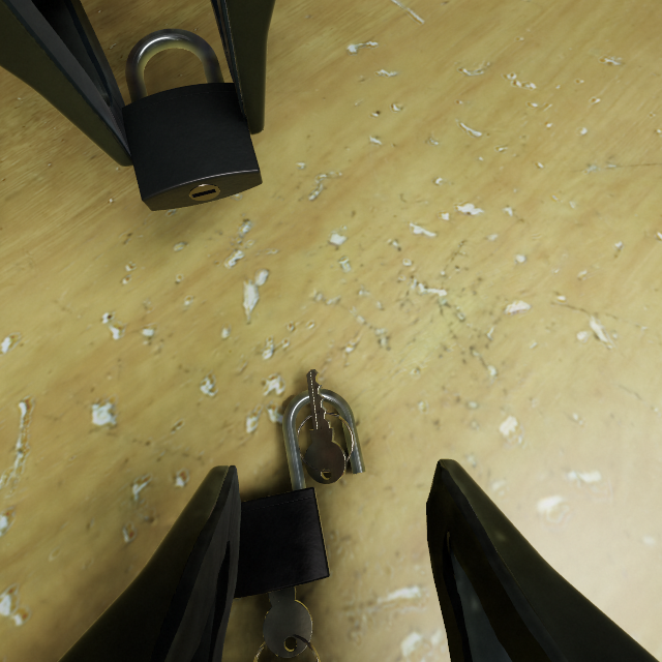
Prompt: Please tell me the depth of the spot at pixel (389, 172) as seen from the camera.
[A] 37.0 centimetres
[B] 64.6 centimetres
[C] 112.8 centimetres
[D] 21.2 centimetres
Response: [D]

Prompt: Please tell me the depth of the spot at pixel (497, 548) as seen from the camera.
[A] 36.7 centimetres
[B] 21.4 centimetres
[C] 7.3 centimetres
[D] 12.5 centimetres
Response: [C]

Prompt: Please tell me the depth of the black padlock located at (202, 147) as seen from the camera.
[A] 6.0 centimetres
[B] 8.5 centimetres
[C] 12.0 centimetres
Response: [C]

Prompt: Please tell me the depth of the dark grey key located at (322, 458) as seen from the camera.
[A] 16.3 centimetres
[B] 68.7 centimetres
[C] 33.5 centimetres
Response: [A]

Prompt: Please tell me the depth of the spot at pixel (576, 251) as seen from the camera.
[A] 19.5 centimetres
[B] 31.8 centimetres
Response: [A]

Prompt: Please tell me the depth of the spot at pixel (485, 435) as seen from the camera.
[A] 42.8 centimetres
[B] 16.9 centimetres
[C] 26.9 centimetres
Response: [B]

